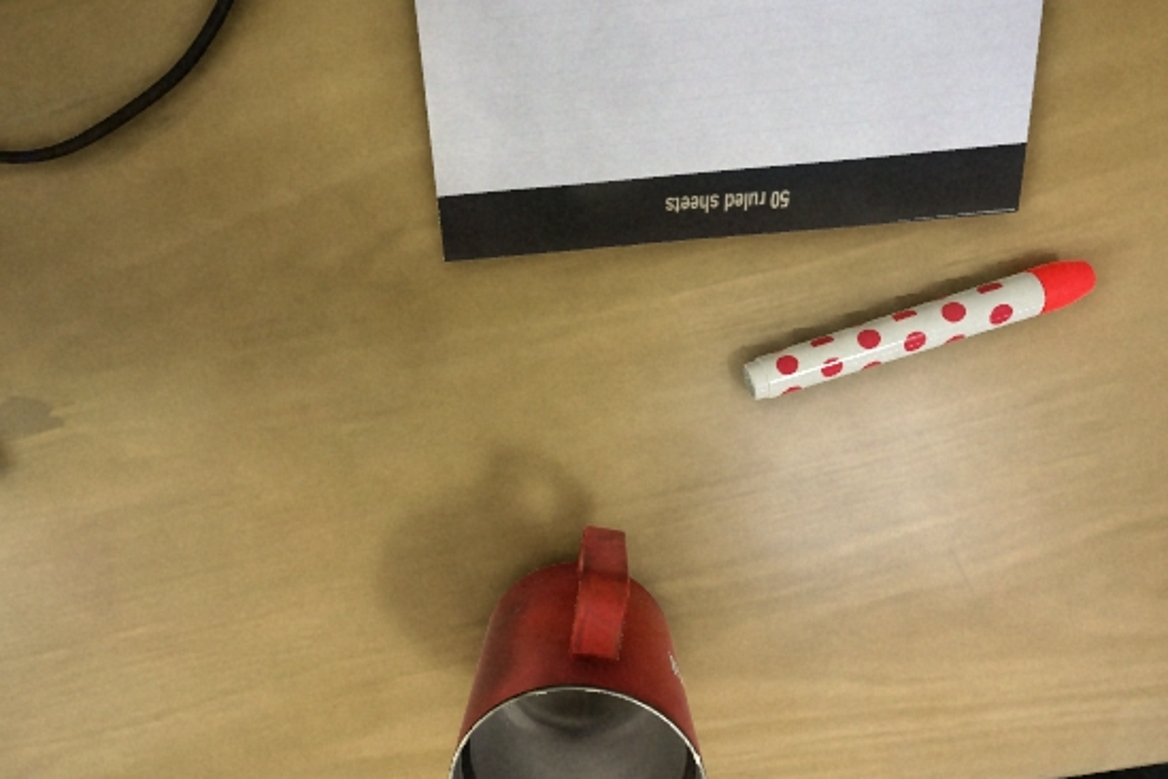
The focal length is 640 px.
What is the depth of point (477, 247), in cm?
25.2
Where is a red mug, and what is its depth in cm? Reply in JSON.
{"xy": [562, 652], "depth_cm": 21.4}
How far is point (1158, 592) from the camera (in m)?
0.275
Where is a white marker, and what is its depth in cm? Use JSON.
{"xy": [830, 362], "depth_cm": 24.3}
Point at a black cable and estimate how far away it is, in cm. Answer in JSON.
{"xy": [60, 150], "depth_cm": 25.2}
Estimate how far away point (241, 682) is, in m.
0.317
